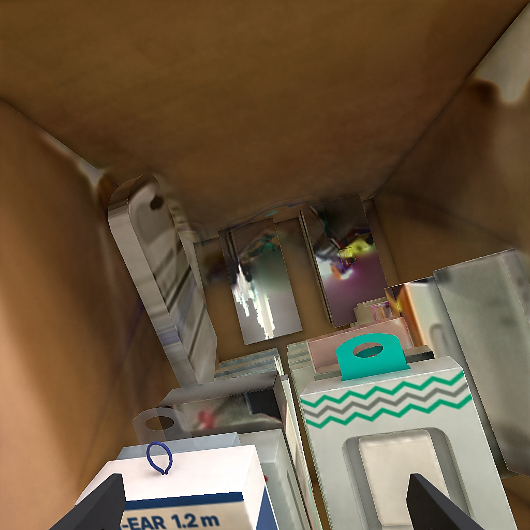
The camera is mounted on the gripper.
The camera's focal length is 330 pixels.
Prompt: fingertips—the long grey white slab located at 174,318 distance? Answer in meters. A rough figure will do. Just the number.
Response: 0.15

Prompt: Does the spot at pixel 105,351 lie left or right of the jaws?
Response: left

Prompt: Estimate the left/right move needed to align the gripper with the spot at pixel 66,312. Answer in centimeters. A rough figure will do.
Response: 12 to the left

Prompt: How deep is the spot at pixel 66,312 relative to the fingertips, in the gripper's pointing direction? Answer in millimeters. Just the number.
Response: 88

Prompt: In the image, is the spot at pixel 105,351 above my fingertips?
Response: Yes.

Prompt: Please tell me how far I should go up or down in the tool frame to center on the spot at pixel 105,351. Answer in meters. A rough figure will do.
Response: 0.01 down

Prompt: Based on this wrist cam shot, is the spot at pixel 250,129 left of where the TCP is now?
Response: Yes.

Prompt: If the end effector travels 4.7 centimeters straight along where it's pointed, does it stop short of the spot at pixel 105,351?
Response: Yes.

